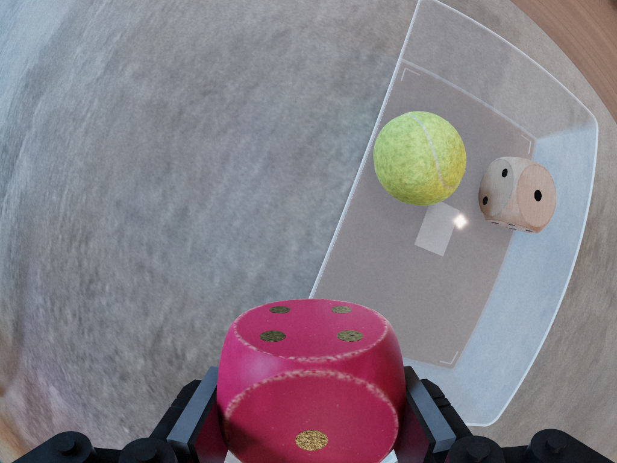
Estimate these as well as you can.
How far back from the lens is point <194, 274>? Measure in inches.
I'd say 8.5 in.
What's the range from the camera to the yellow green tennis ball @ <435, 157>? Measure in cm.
Approximately 14.5 cm.
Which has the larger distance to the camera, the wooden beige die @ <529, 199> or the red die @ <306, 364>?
The farther one is the wooden beige die.
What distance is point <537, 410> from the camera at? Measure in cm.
23.0 cm, roughly.
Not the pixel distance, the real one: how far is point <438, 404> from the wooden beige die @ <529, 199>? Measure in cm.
They're about 16.8 cm apart.
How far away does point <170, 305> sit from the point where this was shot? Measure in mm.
It's roughly 218 mm from the lens.
